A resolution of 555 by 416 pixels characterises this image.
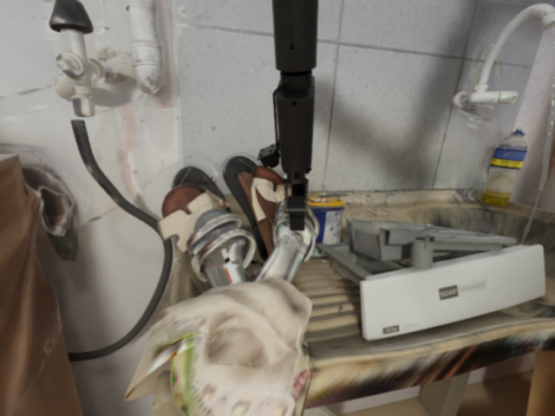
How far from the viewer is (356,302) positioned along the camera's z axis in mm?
408

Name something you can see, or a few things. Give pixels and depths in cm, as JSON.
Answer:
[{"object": "silver sandal", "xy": [214, 252], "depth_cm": 44.4}, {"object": "dark grey hose", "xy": [87, 147], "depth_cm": 45.9}, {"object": "brown sandal", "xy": [182, 210], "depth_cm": 50.1}, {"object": "grey drawer insert", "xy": [379, 244], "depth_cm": 39.2}, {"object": "white tap", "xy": [476, 95], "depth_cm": 70.0}, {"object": "white towel", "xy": [253, 375], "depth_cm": 21.9}]

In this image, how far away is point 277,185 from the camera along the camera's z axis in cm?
57.4

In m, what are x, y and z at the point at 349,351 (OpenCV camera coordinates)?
(0.079, 0.159, 0.306)

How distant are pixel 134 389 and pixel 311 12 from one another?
14.74 inches

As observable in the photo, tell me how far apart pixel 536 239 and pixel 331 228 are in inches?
23.59

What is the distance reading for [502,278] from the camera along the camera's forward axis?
363 millimetres

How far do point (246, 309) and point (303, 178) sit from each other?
187mm

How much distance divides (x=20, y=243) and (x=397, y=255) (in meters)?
0.60

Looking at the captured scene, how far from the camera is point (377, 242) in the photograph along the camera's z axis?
1.301ft

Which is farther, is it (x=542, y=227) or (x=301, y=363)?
(x=542, y=227)

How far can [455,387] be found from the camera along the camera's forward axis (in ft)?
3.32

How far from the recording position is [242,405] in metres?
0.21

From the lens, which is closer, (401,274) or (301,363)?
(301,363)

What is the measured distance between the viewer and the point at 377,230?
46.8 cm

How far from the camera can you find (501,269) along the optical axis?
0.36m

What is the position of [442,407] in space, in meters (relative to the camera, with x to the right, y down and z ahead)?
(0.623, 0.754, 1.040)
